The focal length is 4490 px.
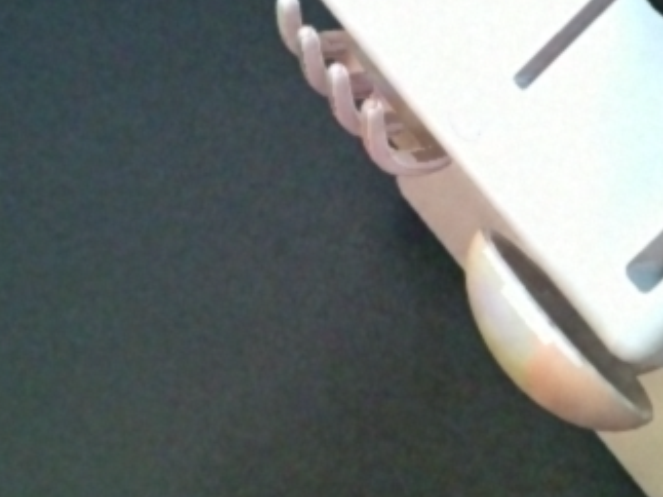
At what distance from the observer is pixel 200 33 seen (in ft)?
2.120

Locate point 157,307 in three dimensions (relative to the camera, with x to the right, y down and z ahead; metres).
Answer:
(-0.024, 0.008, 0.629)

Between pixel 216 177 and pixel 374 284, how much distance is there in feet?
0.091

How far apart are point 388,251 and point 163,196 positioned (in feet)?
0.109

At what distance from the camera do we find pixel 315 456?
0.619 m

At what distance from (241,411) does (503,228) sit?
5.0 cm

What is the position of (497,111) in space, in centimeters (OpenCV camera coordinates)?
(1.9, -1.6, 52.3)

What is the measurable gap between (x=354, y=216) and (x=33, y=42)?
5.4 centimetres

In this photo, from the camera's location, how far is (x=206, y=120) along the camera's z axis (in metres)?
0.641

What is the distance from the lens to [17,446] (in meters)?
0.620

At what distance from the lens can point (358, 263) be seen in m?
0.631

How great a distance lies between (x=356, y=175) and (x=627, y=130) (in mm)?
125

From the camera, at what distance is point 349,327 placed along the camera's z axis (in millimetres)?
627

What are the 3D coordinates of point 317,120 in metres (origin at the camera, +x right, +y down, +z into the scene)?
(-0.002, -0.018, 0.641)

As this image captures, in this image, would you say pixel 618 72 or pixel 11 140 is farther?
pixel 11 140

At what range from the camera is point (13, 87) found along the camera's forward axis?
0.643m

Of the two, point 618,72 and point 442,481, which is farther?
point 442,481

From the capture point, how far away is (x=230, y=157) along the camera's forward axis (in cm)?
63.8

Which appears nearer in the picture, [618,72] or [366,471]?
[618,72]

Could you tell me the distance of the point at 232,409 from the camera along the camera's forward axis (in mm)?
622

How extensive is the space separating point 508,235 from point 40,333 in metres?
0.072
